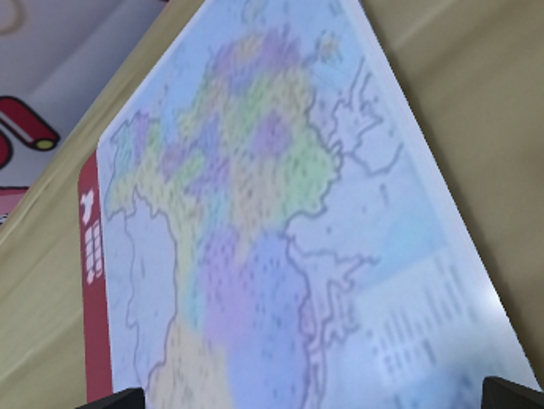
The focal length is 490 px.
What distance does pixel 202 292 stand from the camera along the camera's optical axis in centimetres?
23.1

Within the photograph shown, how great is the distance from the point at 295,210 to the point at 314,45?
6.9cm

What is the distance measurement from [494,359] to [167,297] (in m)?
0.170

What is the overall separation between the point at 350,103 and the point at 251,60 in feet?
0.238

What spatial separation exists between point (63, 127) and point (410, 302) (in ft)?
1.308

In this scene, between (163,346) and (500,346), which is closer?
(500,346)

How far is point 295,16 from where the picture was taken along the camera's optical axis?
21.4 centimetres

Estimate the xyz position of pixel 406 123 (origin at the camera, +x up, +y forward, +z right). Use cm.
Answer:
(2.7, 15.9, 4.5)

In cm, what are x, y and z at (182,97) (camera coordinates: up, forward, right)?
(5.9, 27.8, -4.9)

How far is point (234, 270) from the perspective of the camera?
21.6 cm

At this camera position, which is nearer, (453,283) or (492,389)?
(492,389)

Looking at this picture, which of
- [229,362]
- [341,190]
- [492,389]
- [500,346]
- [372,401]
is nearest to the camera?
[492,389]

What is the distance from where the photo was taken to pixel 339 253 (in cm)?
17.2

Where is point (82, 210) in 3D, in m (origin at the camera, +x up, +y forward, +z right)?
(-0.005, 0.362, -0.132)

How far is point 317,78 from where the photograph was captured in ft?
0.644

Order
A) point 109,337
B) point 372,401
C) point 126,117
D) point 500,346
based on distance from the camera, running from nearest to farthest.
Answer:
point 500,346
point 372,401
point 109,337
point 126,117

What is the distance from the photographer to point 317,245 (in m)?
0.181

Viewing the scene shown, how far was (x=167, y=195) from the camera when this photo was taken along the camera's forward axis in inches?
10.69

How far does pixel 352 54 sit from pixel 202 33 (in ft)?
0.387

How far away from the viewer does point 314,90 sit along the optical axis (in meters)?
0.196

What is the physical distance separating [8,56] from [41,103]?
0.058 m

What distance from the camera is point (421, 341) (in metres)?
0.142

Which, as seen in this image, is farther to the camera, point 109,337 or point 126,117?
point 126,117
